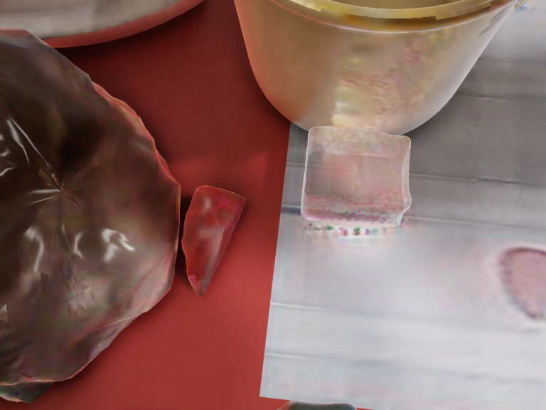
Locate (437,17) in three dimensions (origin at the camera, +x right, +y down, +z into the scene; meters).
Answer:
(0.038, -0.043, 0.145)

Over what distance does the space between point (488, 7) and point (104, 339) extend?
14.7 centimetres

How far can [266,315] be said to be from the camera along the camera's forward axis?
205 millimetres

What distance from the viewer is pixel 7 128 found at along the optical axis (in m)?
0.174

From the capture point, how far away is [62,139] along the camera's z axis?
18.4 centimetres

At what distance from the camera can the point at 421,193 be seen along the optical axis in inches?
8.60

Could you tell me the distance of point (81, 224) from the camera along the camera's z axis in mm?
186

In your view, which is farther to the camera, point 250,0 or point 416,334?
point 416,334

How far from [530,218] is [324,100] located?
0.083 m

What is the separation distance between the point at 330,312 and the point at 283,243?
0.028 m

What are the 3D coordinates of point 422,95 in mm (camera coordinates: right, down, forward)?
(47, -34, 195)

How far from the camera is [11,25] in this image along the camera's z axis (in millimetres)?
214

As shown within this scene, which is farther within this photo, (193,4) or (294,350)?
(193,4)

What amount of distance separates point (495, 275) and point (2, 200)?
0.154 m

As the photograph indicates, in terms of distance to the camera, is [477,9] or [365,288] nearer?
[477,9]

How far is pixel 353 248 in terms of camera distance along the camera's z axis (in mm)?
212

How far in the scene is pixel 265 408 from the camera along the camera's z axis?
0.194 m
